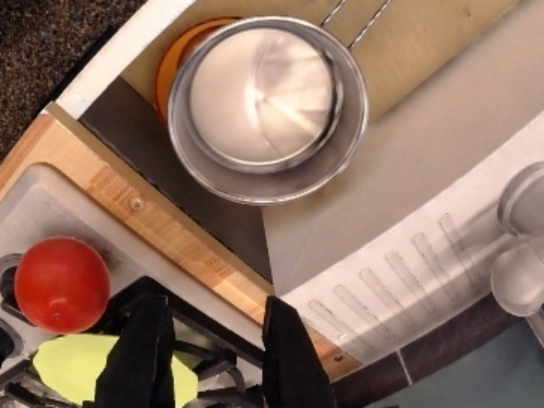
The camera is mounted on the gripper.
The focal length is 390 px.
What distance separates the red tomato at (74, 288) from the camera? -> Around 139mm.
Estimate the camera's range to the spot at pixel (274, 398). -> Roughly 92mm from the viewpoint.
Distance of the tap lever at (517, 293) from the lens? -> Around 170mm.
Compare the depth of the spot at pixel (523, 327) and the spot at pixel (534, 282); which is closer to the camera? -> Should be the spot at pixel (534, 282).
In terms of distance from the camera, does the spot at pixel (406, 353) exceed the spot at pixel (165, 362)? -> yep
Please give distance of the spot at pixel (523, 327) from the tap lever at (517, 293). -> Estimated: 45mm.
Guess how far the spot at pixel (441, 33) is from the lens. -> Maybe 240mm.
